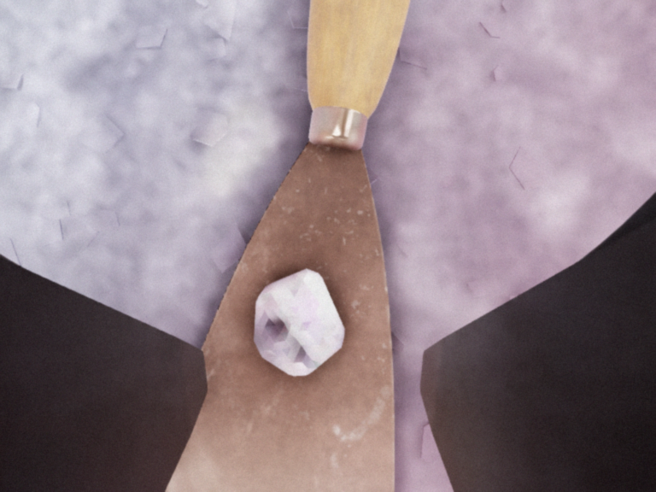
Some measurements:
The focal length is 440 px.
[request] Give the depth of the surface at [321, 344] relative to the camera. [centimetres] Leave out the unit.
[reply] 11.6
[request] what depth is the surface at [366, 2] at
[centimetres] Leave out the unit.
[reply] 11.9
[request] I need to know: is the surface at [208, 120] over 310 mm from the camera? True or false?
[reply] False
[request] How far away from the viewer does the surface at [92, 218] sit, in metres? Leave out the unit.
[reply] 0.135
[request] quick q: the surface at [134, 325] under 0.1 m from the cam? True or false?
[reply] True
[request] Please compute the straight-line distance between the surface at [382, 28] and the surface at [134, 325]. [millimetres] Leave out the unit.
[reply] 99
